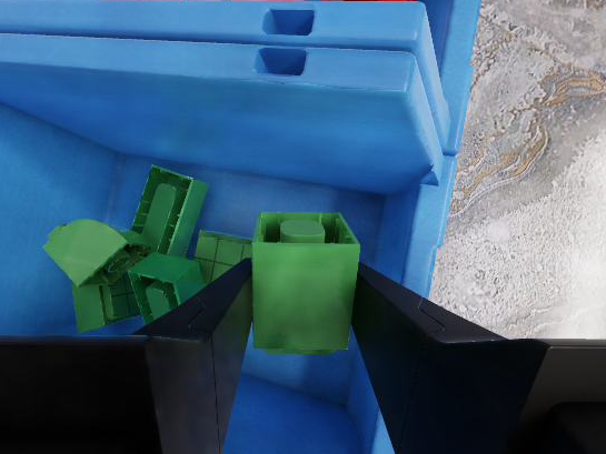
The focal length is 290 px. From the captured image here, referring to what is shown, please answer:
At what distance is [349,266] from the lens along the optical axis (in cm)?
8.8

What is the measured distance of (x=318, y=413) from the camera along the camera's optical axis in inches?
6.37

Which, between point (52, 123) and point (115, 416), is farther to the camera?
point (52, 123)

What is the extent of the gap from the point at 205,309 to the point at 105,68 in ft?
0.243

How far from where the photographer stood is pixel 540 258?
168mm

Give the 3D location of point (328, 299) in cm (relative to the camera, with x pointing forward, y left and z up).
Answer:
(9.2, -0.7, -2.2)

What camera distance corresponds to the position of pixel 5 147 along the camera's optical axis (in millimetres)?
139

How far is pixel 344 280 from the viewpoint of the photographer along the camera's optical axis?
0.090 m

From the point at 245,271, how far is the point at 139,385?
5.6 cm

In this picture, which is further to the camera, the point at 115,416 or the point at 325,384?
the point at 325,384

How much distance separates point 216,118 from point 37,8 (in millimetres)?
62

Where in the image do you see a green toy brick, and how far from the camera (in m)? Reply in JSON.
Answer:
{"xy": [318, 311], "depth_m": 0.093}

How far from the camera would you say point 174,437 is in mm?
43

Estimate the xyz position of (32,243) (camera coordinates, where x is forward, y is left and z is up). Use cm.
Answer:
(16.2, 16.0, -1.0)

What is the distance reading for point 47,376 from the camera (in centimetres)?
3.3

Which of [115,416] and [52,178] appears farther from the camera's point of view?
[52,178]

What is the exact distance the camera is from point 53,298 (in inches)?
7.14

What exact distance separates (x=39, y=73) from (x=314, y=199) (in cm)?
13.7
